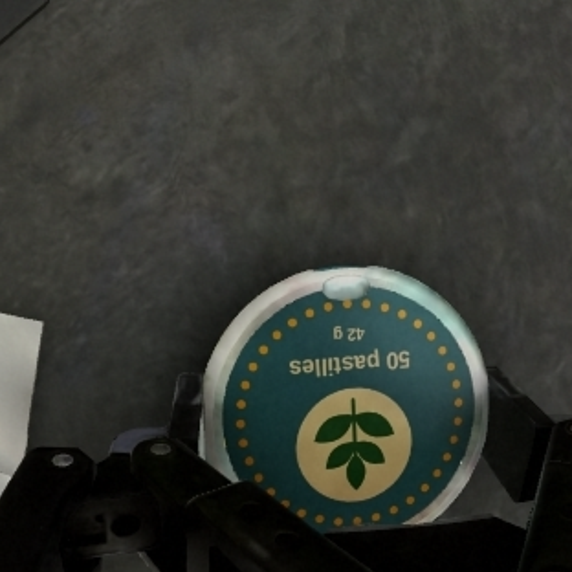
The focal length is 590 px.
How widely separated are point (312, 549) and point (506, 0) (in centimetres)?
20.6

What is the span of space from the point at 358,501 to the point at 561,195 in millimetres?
126

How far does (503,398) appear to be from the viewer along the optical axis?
144mm

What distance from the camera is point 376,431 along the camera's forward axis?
0.149 meters

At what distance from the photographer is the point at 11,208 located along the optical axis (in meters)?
0.174

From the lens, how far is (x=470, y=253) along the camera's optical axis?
18.9 centimetres

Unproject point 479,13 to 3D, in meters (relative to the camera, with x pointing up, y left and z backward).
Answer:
(0.099, -0.075, -0.198)

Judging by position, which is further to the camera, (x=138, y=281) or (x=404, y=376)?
(x=138, y=281)

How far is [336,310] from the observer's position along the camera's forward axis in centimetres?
15.0

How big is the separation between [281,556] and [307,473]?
7.0 cm

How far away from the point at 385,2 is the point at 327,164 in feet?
0.220

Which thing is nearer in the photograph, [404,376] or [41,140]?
[404,376]

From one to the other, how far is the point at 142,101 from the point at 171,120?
0.012m

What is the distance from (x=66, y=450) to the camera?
0.349ft

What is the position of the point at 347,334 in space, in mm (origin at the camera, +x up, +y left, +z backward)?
(-12, -16, -150)

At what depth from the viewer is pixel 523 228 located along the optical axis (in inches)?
7.54

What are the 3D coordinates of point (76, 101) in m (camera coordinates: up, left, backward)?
(0.060, 0.069, -0.179)

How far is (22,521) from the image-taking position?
84 mm

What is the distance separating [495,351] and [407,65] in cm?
10.1

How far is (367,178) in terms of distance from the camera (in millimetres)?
187
